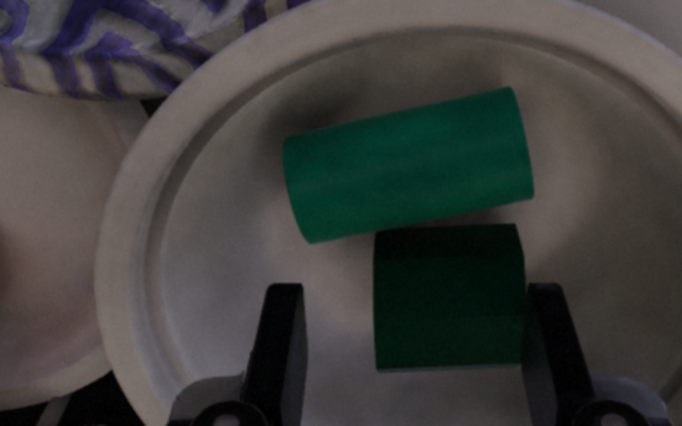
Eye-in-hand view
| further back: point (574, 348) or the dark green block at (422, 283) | the dark green block at (422, 283) |
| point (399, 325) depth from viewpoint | 20 centimeters |
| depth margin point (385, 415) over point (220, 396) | 10 centimeters |
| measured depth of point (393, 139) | 19 centimeters |
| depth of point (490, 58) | 20 centimeters |
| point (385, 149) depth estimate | 19 centimeters |
